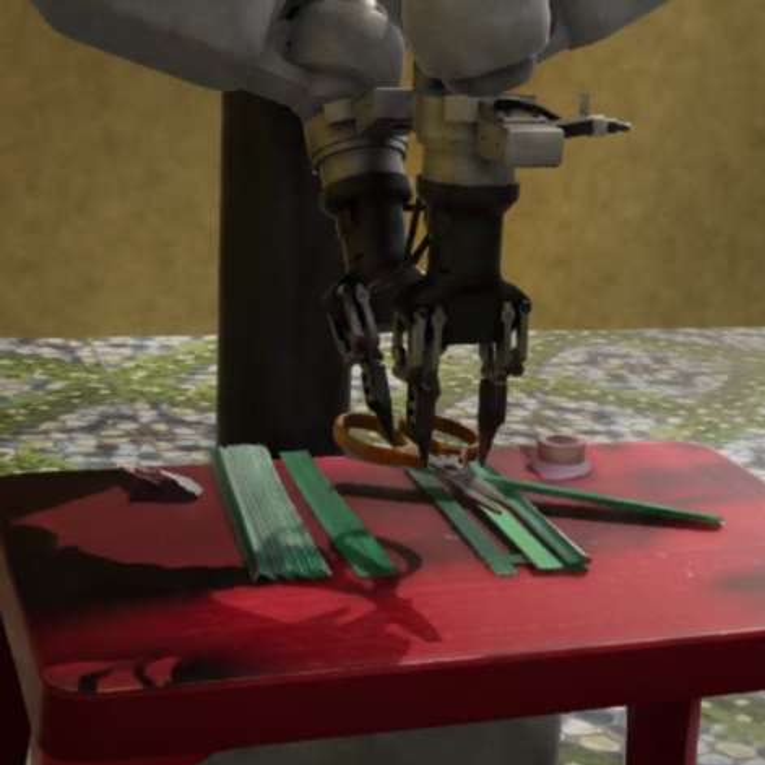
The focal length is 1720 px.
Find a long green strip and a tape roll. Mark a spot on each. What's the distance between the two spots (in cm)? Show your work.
Long green strip: at (299, 470), depth ≈ 140.3 cm
Tape roll: at (548, 450), depth ≈ 145.4 cm
Gap across the image ≈ 20.4 cm
Depth gap = 145.4 − 140.3 = 5.1 cm
Straight-line distance = √(gap across the image² + depth gap²) = √(20.4² + 5.1²) = 21.0 cm
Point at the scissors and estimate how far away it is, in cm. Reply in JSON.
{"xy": [466, 476], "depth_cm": 117.9}
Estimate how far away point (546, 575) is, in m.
1.206
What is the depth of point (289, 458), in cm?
143.3
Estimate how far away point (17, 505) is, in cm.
128.0
